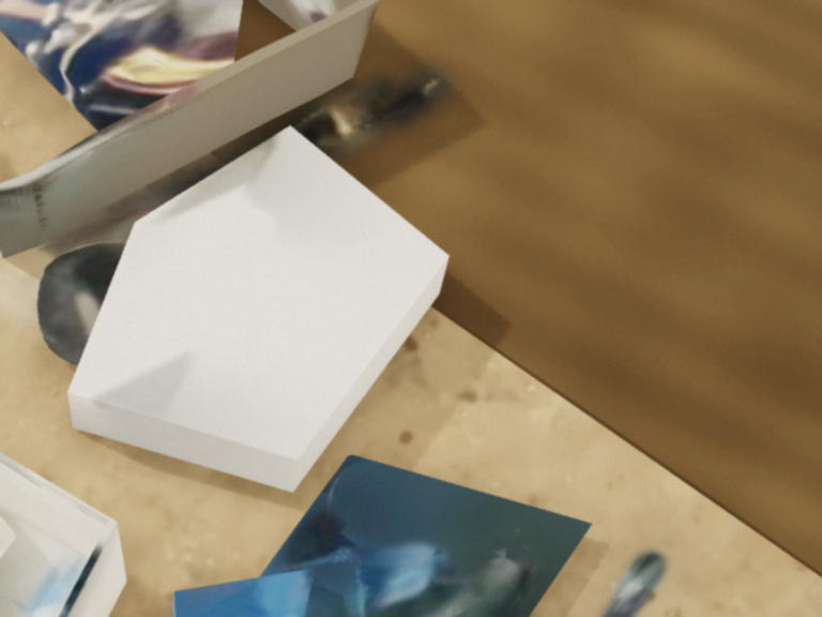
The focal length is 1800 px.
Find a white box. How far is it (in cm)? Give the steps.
Location: (318, 306)
Endpoints: (146, 448), (349, 174)
Size in the image = √((349 − 146)² + (448 − 174)²) = 341 px
Real size ≈ 12.4 cm
Distance from the camera = focal length × real size / size in the image = 1800 × 12.4 / 341 = 65.5 cm
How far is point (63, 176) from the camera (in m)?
0.64
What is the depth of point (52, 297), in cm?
64.9
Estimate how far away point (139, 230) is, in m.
0.64
